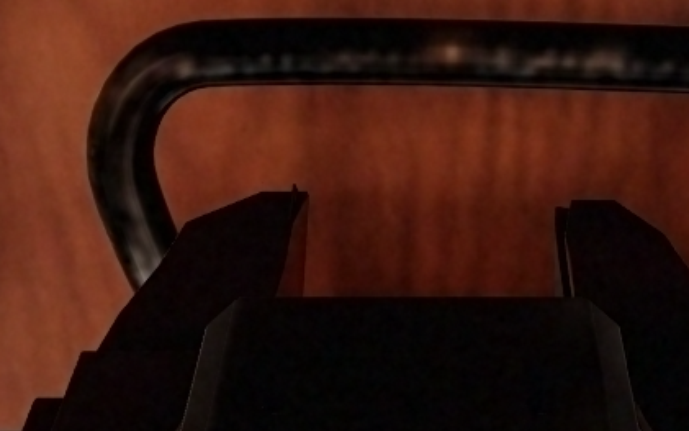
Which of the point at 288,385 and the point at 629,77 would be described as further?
the point at 629,77

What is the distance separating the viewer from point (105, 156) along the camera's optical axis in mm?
177

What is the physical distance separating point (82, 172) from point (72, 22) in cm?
2.5

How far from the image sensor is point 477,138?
217 mm

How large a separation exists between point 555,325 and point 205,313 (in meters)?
0.055

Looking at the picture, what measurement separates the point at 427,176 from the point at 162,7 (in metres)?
0.048

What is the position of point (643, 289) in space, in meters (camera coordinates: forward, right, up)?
(0.143, 0.030, -0.007)

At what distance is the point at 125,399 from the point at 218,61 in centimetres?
5.8

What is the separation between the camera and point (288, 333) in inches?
3.74

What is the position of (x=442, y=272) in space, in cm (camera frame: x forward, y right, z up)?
(23.0, 1.6, -0.9)

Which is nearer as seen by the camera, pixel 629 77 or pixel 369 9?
pixel 629 77

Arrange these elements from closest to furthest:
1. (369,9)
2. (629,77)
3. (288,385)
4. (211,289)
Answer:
(288,385) → (211,289) → (629,77) → (369,9)

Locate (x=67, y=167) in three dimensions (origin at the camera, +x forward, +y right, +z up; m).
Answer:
(0.225, -0.043, 0.007)

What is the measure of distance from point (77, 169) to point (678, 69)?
0.326 ft

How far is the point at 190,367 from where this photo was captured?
13.0 cm

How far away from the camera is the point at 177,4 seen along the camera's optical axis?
20.9 cm

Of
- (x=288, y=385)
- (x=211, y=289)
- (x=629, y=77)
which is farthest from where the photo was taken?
(x=629, y=77)

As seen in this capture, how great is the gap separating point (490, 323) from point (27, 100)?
0.139m

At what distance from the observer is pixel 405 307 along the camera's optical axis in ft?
0.319

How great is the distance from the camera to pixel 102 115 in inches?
6.94

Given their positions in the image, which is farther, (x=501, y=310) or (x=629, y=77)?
(x=629, y=77)

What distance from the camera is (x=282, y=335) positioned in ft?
0.311

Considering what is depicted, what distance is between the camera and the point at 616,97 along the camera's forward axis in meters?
0.212
